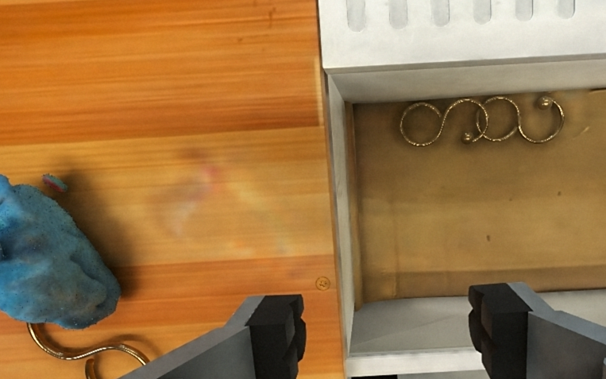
How far does pixel (x=304, y=179) lie from the point of view of this shot? Tell me briefly.

Pixel (x=304, y=179) appears at a camera distance of 0.146 metres.

Given the metal hook at (x=140, y=355) and the blue plush toy at (x=10, y=228), return the one closer to the camera. Answer in a sentence.

Of the metal hook at (x=140, y=355) and the blue plush toy at (x=10, y=228), nearest the camera position is the blue plush toy.

The curved metal wire at (x=543, y=106) is it farther from camera than pixel (x=297, y=119)? (Y/N)

Y

What distance is pixel (x=345, y=70) from the camera at? Answer in a sentence.

From the viewpoint of this photo, pixel (x=345, y=70) is 0.141 metres away.

